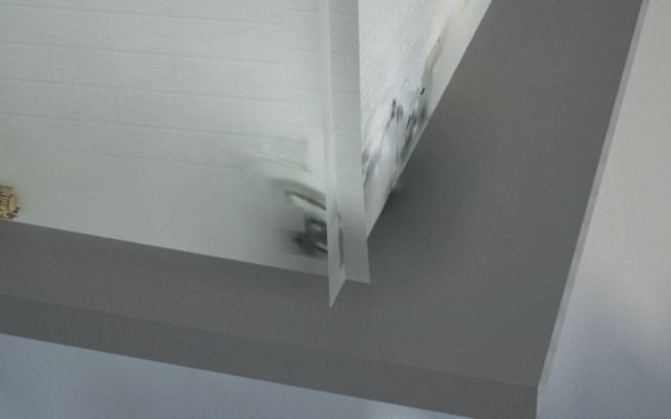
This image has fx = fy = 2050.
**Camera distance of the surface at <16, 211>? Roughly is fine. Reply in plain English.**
Measured from the camera, the surface at <16, 211> is 3.7 m away.

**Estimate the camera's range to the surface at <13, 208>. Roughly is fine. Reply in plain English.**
The photo places the surface at <13, 208> at a depth of 3.7 m.

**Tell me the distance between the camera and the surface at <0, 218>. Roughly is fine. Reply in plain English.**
From where the picture was taken, the surface at <0, 218> is about 3.7 m away.

